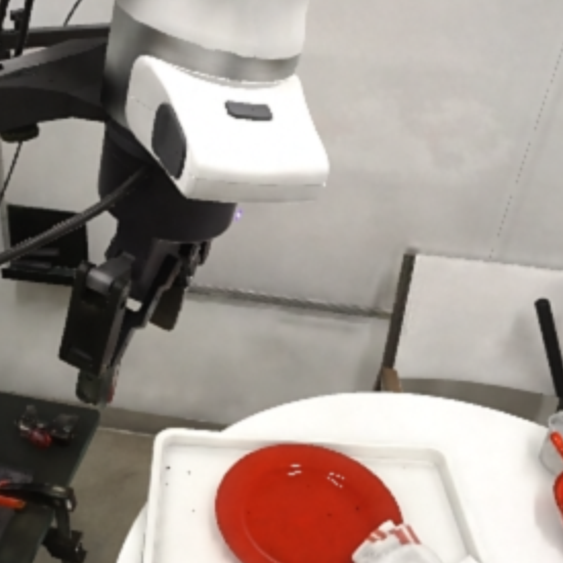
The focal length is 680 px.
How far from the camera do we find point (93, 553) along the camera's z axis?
5.382 ft

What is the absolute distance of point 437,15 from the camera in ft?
4.646

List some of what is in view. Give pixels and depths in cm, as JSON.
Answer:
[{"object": "red plate", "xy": [295, 527], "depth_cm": 91.9}]

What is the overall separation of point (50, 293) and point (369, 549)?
1232 mm

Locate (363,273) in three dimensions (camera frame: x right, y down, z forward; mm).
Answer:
(197, -17, 1709)

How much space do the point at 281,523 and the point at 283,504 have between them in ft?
0.109

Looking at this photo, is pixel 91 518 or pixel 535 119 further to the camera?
pixel 91 518

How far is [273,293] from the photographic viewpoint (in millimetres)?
1749

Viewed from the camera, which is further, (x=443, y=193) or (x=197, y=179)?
(x=443, y=193)

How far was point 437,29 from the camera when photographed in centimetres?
142.9

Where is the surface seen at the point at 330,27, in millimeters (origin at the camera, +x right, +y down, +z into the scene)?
(94, -508, 1433)

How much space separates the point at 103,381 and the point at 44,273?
4.505ft

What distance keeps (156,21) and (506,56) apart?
51.67 inches

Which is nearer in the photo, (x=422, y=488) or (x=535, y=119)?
(x=422, y=488)

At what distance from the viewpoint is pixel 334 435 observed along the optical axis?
3.610 feet

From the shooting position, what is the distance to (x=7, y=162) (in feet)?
5.265

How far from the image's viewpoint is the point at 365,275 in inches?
67.40

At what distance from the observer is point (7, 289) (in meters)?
1.795
